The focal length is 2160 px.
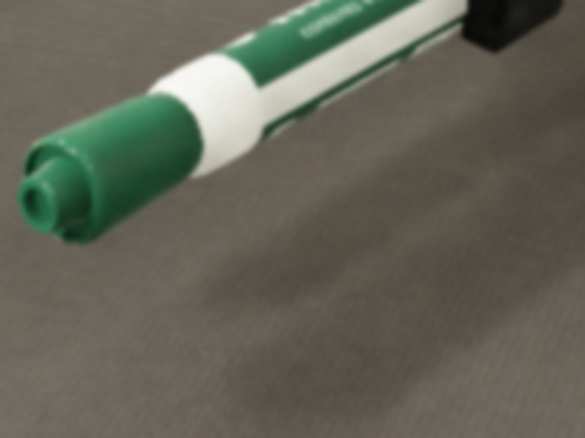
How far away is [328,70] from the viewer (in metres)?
0.355

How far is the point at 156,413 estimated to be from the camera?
1.110 feet

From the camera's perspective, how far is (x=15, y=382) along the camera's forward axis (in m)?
0.345

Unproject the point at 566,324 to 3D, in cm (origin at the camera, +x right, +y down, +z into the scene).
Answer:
(4.5, 1.7, 35.6)

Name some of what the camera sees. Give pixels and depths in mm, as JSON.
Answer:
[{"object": "pen", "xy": [385, 15], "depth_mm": 363}]

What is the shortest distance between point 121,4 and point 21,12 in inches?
0.83

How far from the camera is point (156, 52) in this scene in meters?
0.435

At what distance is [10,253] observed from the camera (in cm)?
37.6

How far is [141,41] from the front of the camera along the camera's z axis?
0.439 meters

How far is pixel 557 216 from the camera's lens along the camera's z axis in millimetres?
382

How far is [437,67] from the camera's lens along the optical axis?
0.425 metres

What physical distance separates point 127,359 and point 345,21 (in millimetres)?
66

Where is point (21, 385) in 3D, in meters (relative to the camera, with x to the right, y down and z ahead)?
(-0.043, 0.026, 0.344)
